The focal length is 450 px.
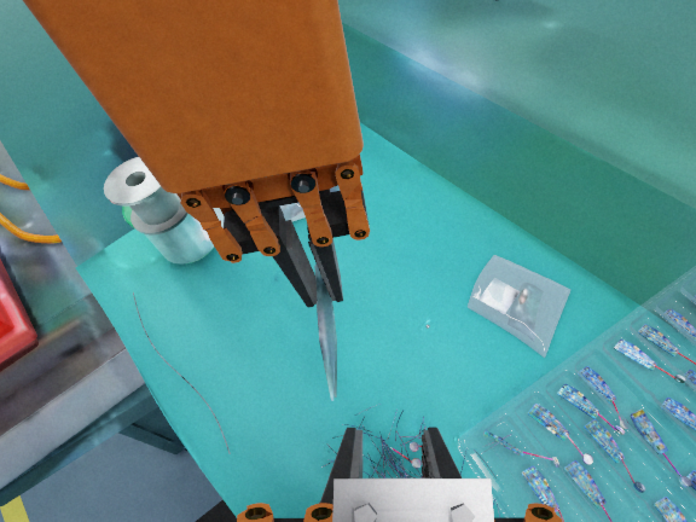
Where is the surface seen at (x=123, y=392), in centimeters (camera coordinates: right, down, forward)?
(-32.9, 19.4, 68.8)

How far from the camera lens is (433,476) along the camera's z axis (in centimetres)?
16.3

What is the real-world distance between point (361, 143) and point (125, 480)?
3.899 feet

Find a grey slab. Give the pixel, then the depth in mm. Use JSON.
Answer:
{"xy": [68, 371], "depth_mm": 627}

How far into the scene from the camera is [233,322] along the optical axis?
396 mm

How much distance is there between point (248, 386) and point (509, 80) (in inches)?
17.41

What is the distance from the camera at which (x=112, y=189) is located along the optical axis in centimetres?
35.6

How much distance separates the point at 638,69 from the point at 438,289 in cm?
37.4

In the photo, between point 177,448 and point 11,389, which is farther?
point 177,448

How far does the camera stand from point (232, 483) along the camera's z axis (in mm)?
323

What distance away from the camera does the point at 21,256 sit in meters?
0.645

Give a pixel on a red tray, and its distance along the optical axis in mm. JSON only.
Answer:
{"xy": [13, 343], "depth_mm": 518}

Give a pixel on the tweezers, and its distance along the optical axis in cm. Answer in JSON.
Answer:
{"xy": [325, 315], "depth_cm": 27.7}

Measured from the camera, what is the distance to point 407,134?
0.493 meters

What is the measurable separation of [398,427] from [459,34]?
50.7 centimetres

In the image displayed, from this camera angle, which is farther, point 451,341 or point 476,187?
point 476,187

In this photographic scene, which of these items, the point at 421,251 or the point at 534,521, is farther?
the point at 421,251

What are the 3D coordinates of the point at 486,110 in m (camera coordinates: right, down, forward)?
(0.157, -0.170, 0.495)

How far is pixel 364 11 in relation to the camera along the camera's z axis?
25.57 inches

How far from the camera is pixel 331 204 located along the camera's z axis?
0.231m
